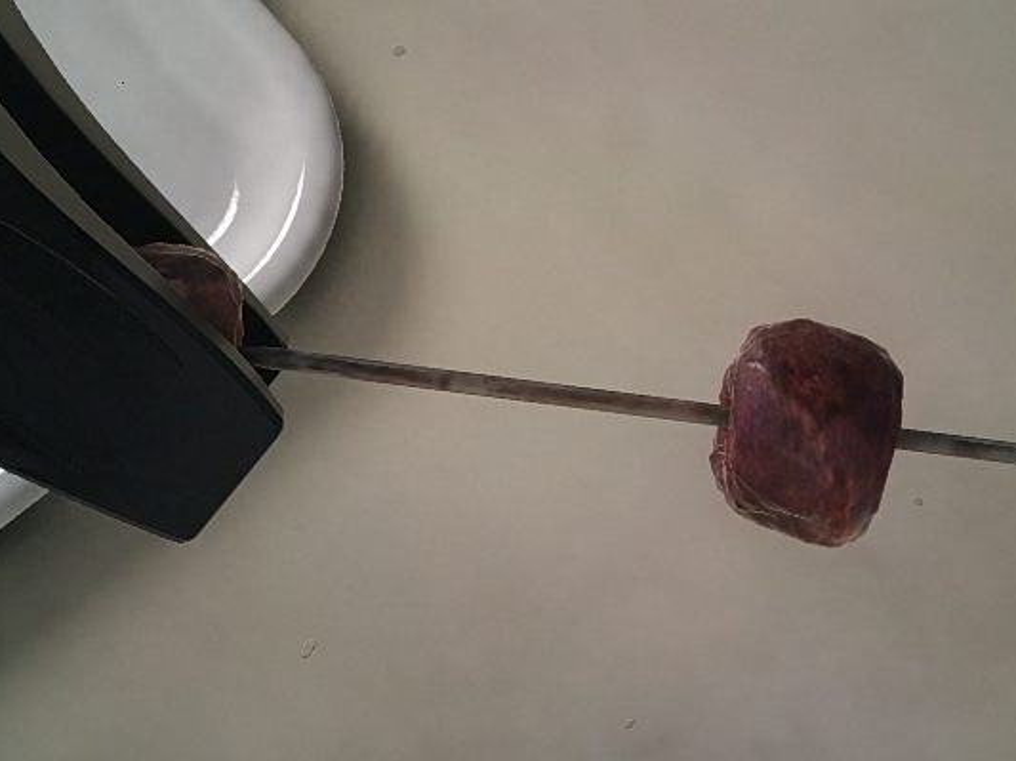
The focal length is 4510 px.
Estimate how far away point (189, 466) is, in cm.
54.4
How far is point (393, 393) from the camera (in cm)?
68.7
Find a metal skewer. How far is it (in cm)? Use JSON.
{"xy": [252, 357], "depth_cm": 55.5}
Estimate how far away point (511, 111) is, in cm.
70.0
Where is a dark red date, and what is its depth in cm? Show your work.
Pixel: (788, 416)
Endpoints: (776, 531), (833, 326)
Span in the image = sqrt((833 - 776)^2 + (531 - 326)^2) = 213 px
Physical span: about 2.7 cm
Distance = focal length * physical span / span in the image = 4510 * 2.7 / 213 = 57.2 cm
